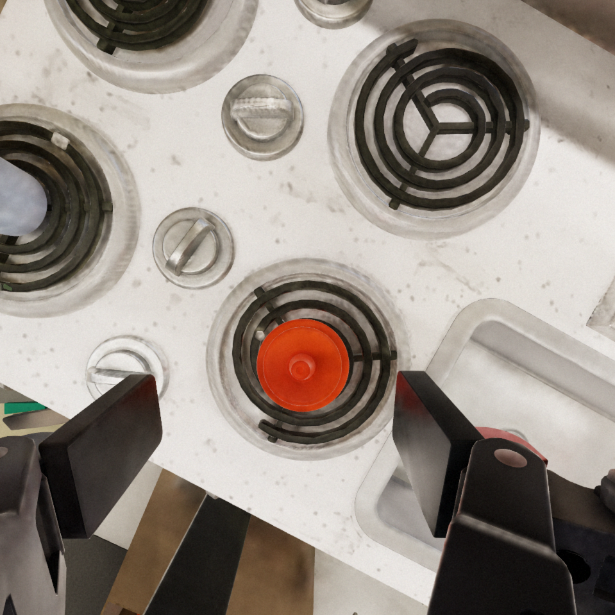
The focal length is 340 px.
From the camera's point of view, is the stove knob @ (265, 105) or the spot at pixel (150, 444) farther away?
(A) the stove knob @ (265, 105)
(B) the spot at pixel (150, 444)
(A) the stove knob @ (265, 105)
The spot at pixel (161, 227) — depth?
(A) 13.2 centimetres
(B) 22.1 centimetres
(B) 22.1 centimetres
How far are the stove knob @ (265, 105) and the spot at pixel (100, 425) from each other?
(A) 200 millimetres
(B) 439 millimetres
(A) 200 millimetres
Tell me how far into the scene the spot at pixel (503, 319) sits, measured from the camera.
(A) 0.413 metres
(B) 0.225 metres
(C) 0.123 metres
(B) 0.225 metres
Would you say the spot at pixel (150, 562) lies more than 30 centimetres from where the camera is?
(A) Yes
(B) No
(A) Yes
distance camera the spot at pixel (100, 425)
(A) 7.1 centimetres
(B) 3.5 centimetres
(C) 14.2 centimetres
(A) 7.1 centimetres
